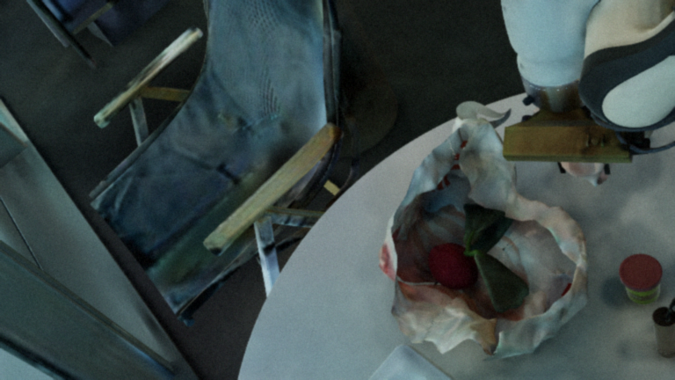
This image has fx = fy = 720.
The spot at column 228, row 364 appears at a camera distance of two hundred four centimetres.
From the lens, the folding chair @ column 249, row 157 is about one hundred ninety-five centimetres away.
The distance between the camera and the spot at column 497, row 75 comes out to two hundred thirty centimetres.
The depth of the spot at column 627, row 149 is seventy-six centimetres.
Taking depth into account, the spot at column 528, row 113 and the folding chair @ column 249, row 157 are ninety-six centimetres apart.
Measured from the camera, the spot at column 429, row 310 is ninety-seven centimetres away.
